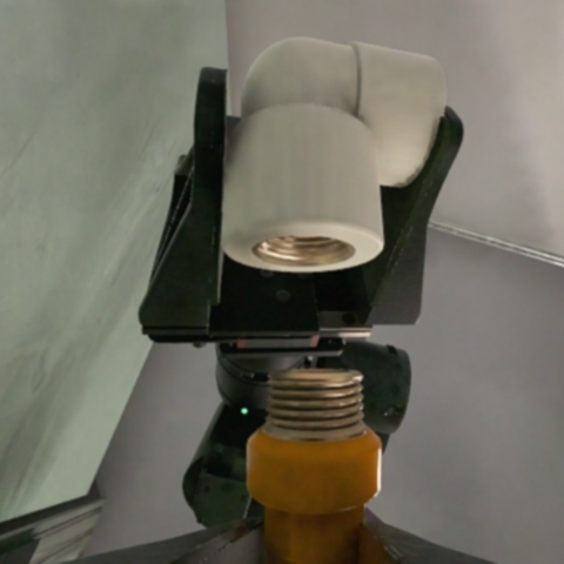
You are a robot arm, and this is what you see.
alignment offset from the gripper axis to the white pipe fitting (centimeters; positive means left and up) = [-0.6, 8.1]
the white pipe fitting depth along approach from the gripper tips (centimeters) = 1.3
